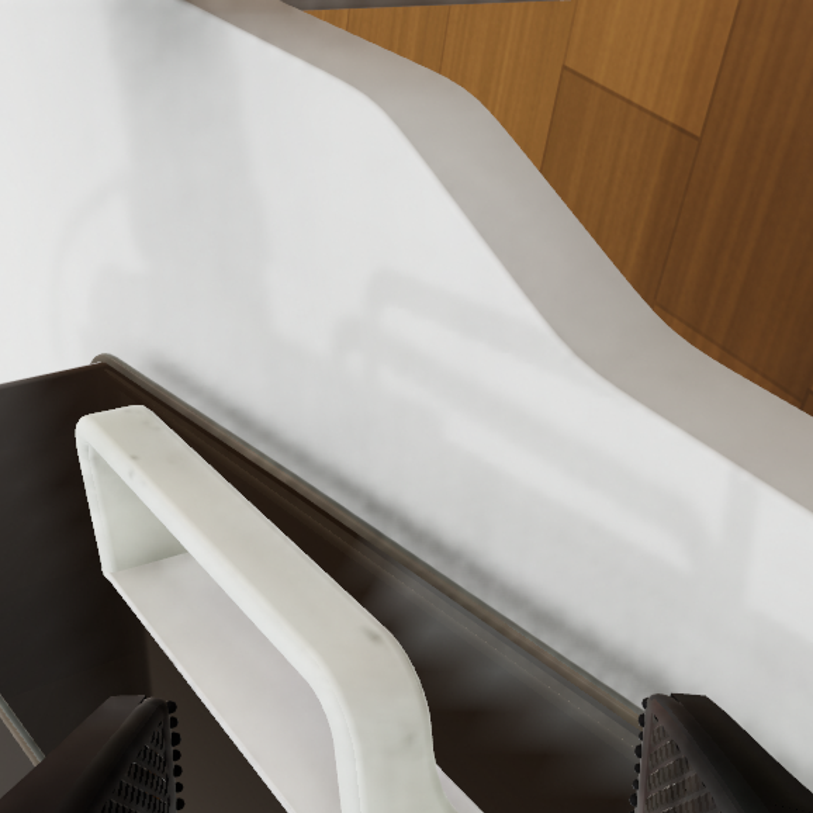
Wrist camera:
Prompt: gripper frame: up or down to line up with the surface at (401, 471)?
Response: down

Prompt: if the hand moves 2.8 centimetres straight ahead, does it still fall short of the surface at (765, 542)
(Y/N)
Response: Y

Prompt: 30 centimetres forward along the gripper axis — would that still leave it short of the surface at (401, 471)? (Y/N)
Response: N

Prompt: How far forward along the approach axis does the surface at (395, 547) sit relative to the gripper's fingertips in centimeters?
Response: roughly 11.8 centimetres

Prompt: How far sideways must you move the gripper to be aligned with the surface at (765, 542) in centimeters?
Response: 5.3 centimetres right

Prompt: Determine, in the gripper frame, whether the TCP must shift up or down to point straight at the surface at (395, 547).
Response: down

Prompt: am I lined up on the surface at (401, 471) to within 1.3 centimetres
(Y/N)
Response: N

